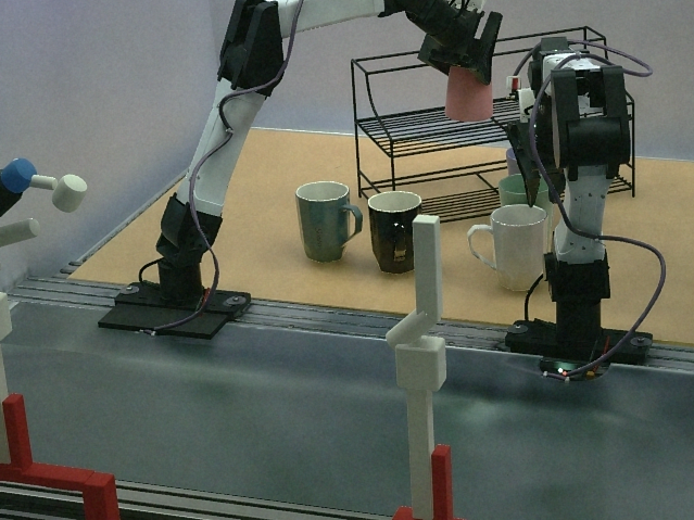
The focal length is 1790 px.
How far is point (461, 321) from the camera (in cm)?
260.3
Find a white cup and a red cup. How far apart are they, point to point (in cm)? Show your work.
White cup: at (516, 222), depth ~ 270.1 cm
Red cup: at (474, 101), depth ~ 286.1 cm
Offset across the image ~ 20.5 cm
Depth offset = 286.1 - 270.1 = 16.0 cm
Distance = sqrt(offset across the image**2 + depth offset**2) = sqrt(20.5**2 + 16.0**2) = 26.0 cm
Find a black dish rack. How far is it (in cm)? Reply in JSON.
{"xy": [377, 117], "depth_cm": 286.6}
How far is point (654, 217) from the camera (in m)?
2.921
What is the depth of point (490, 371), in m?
2.446
